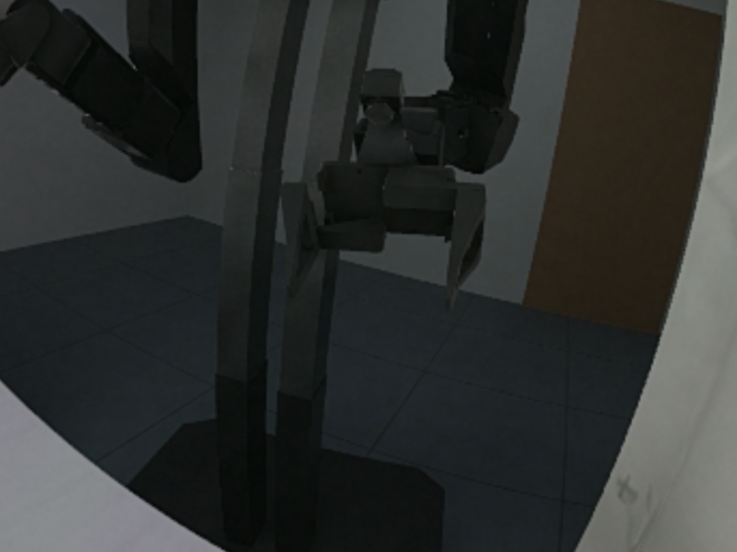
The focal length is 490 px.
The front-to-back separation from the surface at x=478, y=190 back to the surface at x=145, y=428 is 1043 millimetres.
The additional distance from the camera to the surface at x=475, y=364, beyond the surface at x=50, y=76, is 1721 millimetres.
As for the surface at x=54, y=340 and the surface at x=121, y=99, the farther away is the surface at x=54, y=340.
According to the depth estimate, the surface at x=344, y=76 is 526 millimetres from the camera.
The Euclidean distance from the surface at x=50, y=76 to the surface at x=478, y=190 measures 444 millimetres.
